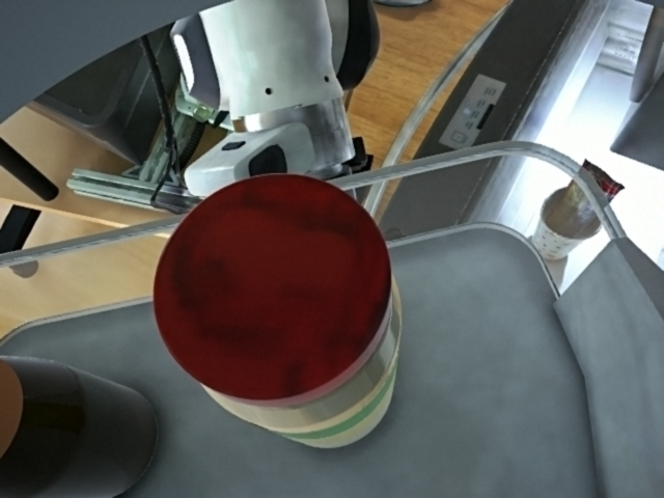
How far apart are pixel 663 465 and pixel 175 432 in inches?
8.74

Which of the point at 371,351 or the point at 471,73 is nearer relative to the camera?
the point at 371,351

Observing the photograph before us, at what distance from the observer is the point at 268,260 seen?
0.130 metres

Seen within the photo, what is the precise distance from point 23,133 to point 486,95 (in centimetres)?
87.7

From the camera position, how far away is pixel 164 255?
0.437 feet

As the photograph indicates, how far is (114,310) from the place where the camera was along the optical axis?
0.299 meters

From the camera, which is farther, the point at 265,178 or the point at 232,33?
the point at 232,33

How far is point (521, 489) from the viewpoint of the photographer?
0.784 ft

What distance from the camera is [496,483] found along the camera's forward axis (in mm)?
241

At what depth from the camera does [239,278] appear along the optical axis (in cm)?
12.9

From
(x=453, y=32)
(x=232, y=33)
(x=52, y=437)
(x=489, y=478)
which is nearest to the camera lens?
(x=52, y=437)

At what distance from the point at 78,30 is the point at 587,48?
1.018m

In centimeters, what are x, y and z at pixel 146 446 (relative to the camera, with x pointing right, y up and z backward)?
(-9.3, -10.0, -25.1)

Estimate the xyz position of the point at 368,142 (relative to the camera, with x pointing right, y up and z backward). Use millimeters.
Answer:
(131, 377, -1766)

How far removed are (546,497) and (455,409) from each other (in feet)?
0.182

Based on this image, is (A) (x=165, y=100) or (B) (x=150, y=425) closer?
(B) (x=150, y=425)

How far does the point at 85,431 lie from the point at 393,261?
0.580ft

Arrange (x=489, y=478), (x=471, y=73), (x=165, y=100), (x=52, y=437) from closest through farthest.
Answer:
(x=52, y=437) → (x=489, y=478) → (x=165, y=100) → (x=471, y=73)

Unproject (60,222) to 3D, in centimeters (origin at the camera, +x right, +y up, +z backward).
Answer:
(-95.4, 9.3, -175.1)

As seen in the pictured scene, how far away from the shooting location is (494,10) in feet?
6.433

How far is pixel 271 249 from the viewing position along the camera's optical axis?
131mm

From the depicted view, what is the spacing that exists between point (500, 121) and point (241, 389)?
0.727 metres

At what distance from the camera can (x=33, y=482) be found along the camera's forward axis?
18.4cm
